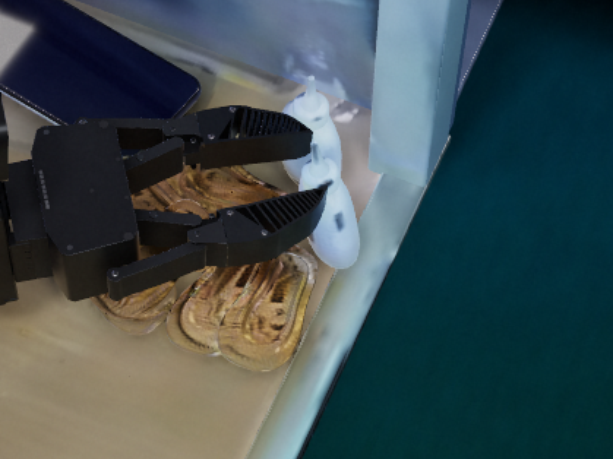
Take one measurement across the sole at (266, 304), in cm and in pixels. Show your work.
Real size: about 3.9 cm
Opposite edges: (243, 293), (302, 323)
Size in pixels = sqrt((302 - 243)^2 + (323 - 293)^2) = 66 px
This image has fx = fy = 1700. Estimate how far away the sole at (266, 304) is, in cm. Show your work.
Distance = focal length * real size / size in pixels = 1700 * 3.9 / 66 = 100.5 cm
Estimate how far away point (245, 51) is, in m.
1.06
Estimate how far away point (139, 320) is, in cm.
98.1
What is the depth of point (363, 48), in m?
1.01
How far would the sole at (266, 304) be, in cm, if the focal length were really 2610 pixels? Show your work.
Distance = focal length * real size / size in pixels = 2610 * 3.9 / 66 = 154.2 cm
